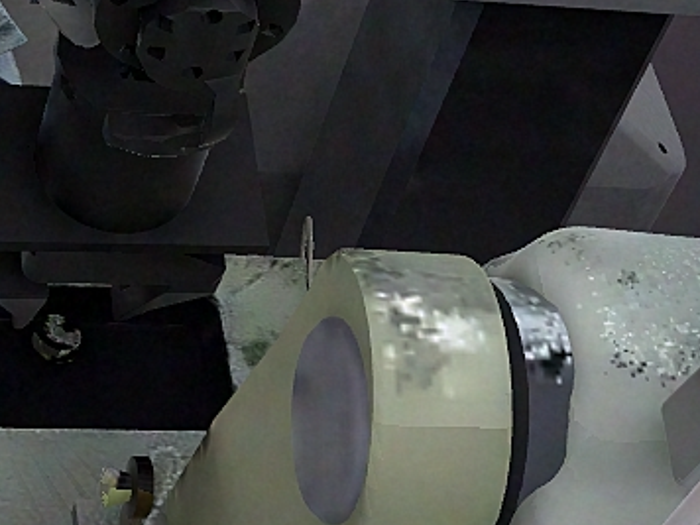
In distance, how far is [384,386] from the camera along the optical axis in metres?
0.566

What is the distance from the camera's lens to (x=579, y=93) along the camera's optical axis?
3.780ft

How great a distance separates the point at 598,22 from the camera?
3.645 feet

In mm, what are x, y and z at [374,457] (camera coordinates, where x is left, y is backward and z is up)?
(-6, -567, -51)

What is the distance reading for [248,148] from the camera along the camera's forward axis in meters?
0.751

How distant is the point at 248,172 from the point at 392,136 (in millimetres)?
442

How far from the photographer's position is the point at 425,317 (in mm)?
577

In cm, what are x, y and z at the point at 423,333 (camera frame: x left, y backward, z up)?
(-2.0, -57.4, -1.9)

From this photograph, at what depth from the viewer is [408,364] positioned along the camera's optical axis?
0.569m

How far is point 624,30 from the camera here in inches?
44.07

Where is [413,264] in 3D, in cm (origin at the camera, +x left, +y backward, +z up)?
(-1.8, -59.2, 0.0)

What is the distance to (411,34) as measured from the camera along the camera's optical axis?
1157mm

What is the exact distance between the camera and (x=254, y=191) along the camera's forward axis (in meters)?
0.742
